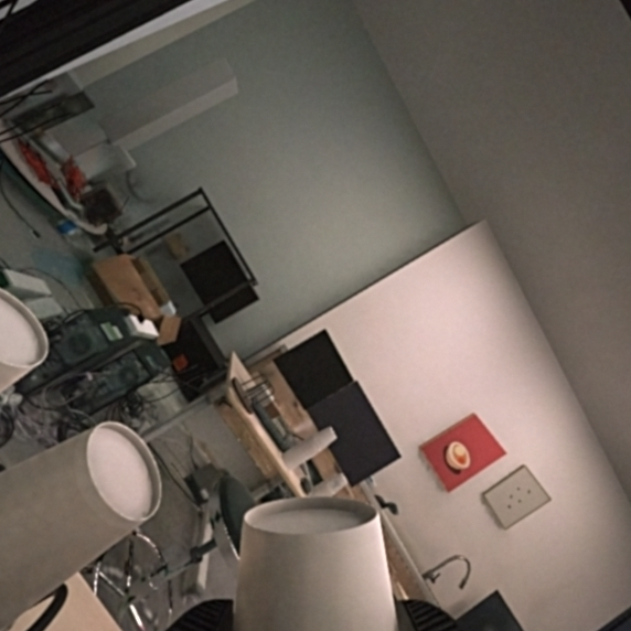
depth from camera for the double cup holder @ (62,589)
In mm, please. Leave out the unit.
183

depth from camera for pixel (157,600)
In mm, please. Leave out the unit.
1237

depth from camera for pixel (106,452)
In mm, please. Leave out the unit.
167

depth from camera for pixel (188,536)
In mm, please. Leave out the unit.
1635

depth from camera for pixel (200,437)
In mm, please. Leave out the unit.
1643

